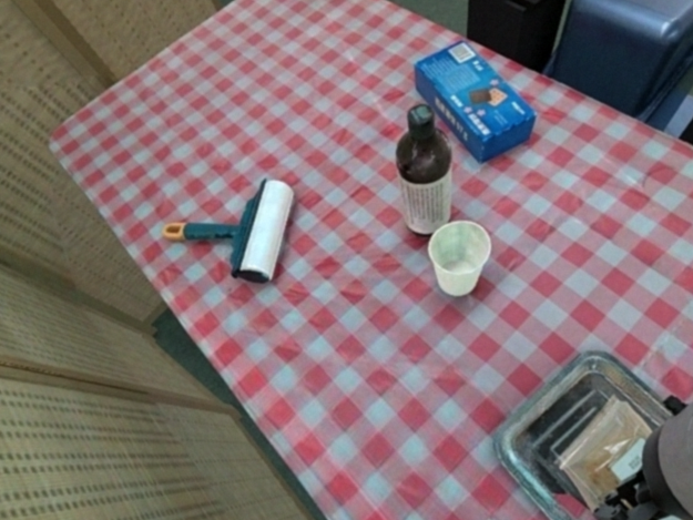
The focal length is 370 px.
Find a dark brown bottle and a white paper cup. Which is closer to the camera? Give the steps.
Dark brown bottle: at (429, 177), depth: about 42.4 cm
White paper cup: at (449, 254), depth: about 51.0 cm
Compare the depths: 42.4 < 51.0
Closer: dark brown bottle
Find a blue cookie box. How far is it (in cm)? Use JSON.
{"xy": [456, 102], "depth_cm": 57.5}
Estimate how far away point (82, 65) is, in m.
0.841
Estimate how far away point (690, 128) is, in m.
0.619
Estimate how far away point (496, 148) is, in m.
0.566
